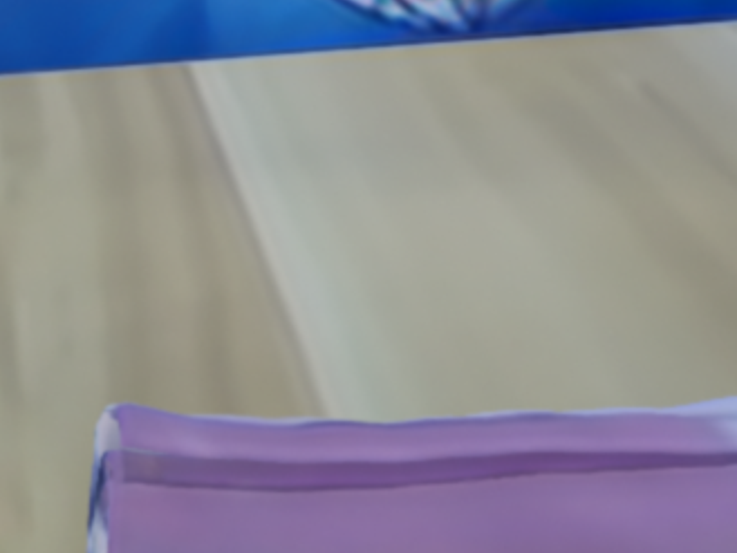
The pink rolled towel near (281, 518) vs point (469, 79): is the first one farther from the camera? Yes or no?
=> No
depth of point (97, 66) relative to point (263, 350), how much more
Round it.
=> 18 centimetres farther.
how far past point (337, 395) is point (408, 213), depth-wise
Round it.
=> 9 centimetres farther.
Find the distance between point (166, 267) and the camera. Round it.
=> It's 45 centimetres away.
